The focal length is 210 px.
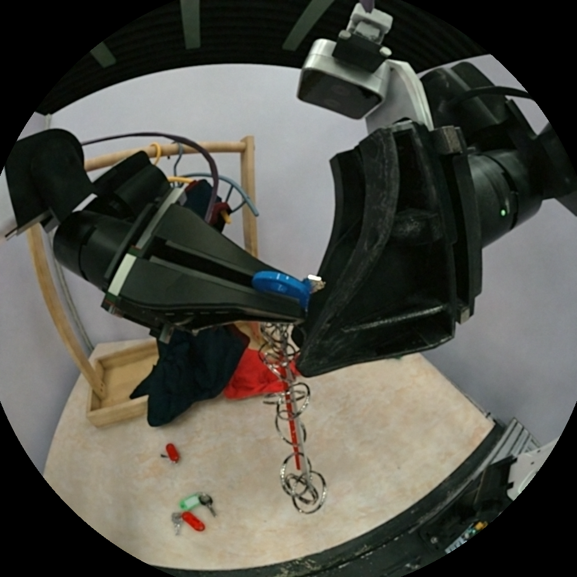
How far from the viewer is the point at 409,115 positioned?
0.198ft

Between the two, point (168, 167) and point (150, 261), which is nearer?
point (150, 261)

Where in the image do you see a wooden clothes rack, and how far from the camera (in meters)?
[124, 365], 0.508 meters

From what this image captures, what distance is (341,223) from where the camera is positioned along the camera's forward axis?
0.110m

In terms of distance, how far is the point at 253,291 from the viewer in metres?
0.086

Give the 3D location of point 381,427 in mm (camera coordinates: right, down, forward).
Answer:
(201, 301, 364)

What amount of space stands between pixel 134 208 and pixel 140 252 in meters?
0.103

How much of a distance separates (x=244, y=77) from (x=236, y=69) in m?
0.043

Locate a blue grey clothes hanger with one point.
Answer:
[225,179]

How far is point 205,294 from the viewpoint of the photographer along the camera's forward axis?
0.082 metres

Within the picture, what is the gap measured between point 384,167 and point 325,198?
681 millimetres

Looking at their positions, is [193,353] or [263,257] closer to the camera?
[193,353]

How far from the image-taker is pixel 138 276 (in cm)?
7.9

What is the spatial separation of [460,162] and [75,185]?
20.9 centimetres

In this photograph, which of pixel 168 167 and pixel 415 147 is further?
pixel 168 167

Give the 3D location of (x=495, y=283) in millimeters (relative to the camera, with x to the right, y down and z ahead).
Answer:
(523, -12, 360)

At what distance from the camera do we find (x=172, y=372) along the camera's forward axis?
384mm

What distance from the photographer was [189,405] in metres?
0.383

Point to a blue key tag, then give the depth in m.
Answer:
(300, 294), 0.076 m

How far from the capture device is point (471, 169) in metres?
0.068
